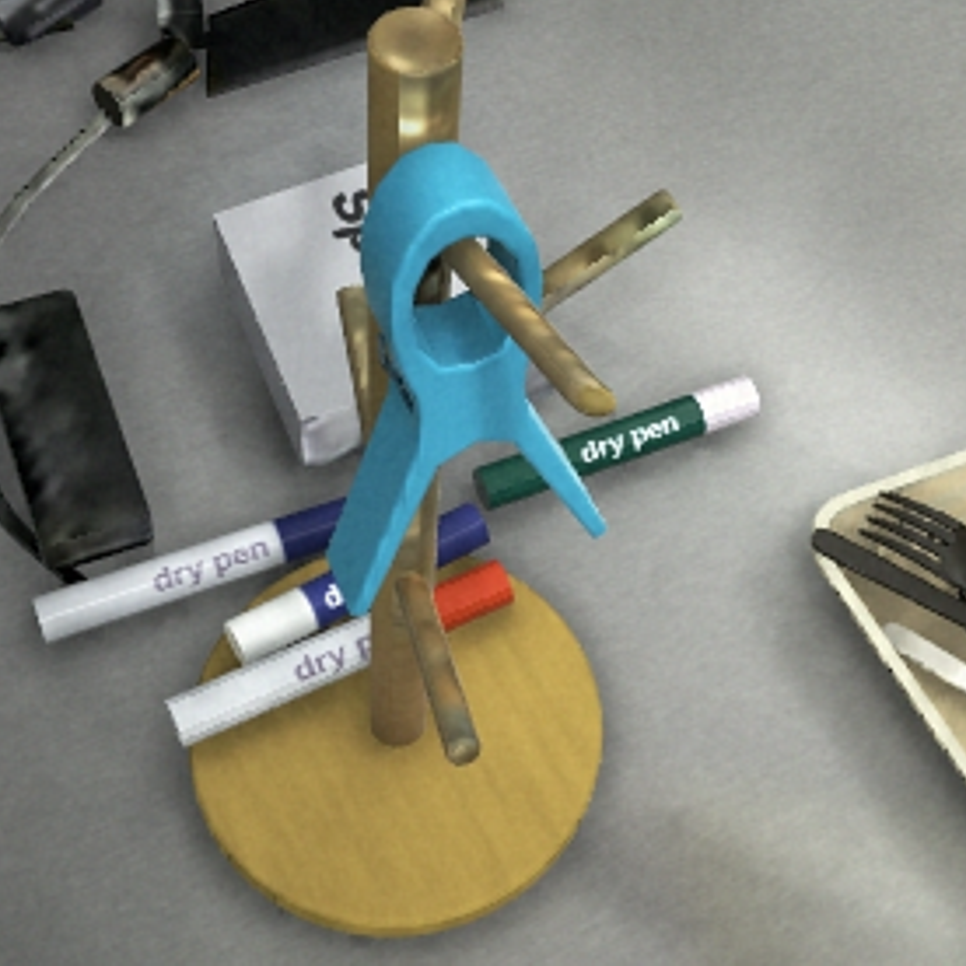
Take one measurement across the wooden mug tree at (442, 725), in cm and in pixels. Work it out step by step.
Real span ≈ 13.9 cm
Opposite edges: (282, 906), (549, 605)
Span in the image = √((549 − 282)² + (906 − 605)²) = 402 px
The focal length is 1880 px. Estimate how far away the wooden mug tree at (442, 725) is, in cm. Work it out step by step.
Distance = focal length × real span / span in the image = 1880 × 13.9 / 402 = 65.0 cm
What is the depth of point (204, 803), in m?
0.623
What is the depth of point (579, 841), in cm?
64.4
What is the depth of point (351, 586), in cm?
45.4
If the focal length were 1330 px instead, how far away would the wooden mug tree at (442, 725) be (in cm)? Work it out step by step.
Distance = focal length × real span / span in the image = 1330 × 13.9 / 402 = 46.0 cm
